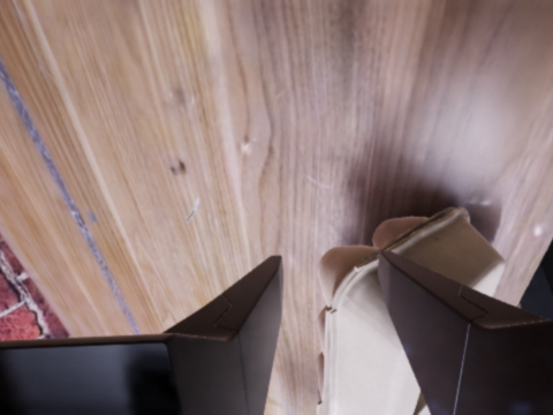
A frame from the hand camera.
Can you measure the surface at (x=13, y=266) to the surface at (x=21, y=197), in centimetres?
23

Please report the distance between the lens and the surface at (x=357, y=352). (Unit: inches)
5

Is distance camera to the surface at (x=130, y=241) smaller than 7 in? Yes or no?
No.

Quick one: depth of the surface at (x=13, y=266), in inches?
24

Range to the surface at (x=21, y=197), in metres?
0.46

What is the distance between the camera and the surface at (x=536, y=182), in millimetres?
144

